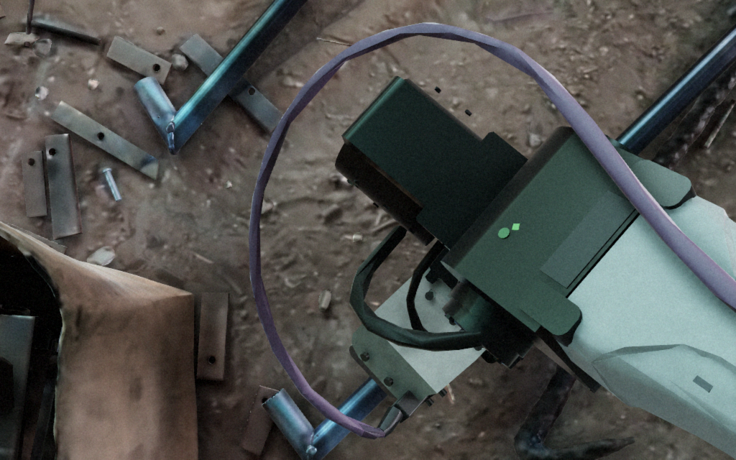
Q: Quick one: depth of the dark pipe near [253, 39]?
A: 20.9 inches
Q: which of point [241, 68] and point [500, 342] does the camera see from farther away
A: point [241, 68]
Q: What's the z-distance of the metal plate near [213, 343] from the camera?
A: 21.2 inches
